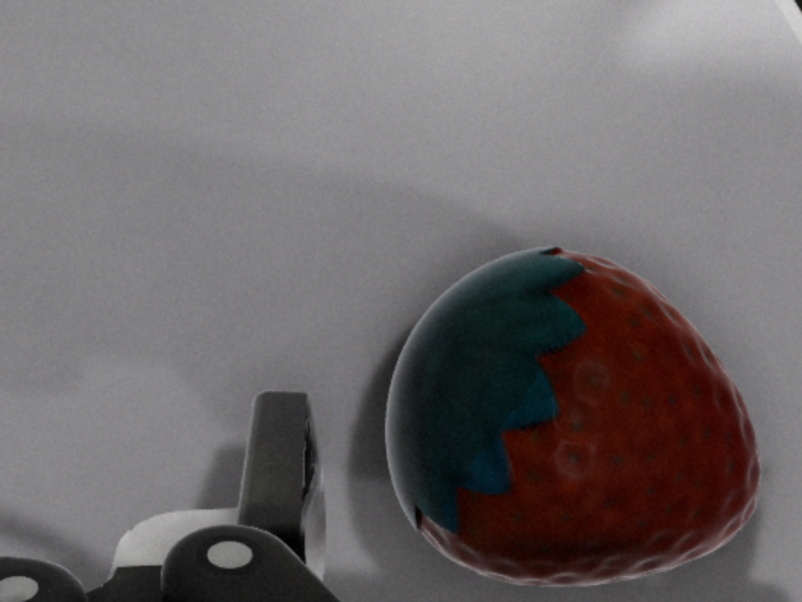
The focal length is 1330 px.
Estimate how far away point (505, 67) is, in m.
0.180
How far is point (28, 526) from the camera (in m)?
0.207
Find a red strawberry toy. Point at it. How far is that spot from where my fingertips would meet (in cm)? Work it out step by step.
Where the fingertips would meet: pixel (574, 439), depth ≈ 17.0 cm
Red strawberry toy: pixel (551, 438), depth ≈ 15.3 cm
Ahead = object depth − fingertip depth = 15.3 − 17.0 = -1.7 cm
Right of the fingertips ≈ -0.7 cm
Down from the fingertips ≈ -0.2 cm
Total distance = √(ahead² + right² + down²) = √((-1.7)² + (-0.7)² + (-0.2)²) = 1.8 cm
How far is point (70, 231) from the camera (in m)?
0.191
